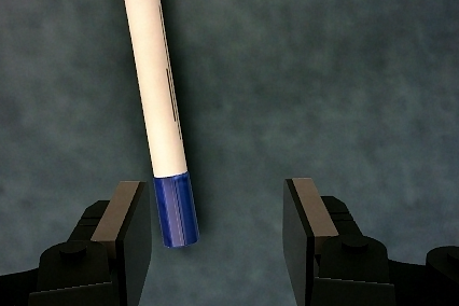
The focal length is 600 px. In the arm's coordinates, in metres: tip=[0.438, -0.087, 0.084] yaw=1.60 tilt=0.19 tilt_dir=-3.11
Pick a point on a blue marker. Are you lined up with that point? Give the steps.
Blue marker: pixel (148, 16)
Spot straight below the gripper: (218, 163)
Offset right in the image: about -0.027 m
Offset up in the image: about 0.062 m
Image right, in the arm's axes = (cos(yaw), sin(yaw)) = (cos(1.60), sin(1.60)) = (-0.029, 1.000)
Image up, in the arm's axes = (-sin(yaw), cos(yaw)) = (-1.000, -0.029)
Move = offset right * image right + offset up * image up = -0.027 * (-0.029, 1.000) + 0.062 * (-1.000, -0.029) = (-0.061, -0.029) m
Target = tip + move = (0.438, -0.087) + (-0.061, -0.029) = (0.377, -0.116) m
Length of the move = sqrt((-0.061)^2 + (-0.029)^2) = 0.068 m
Lined up (within 0.02 m)? 0.068 >= 0.02, so no
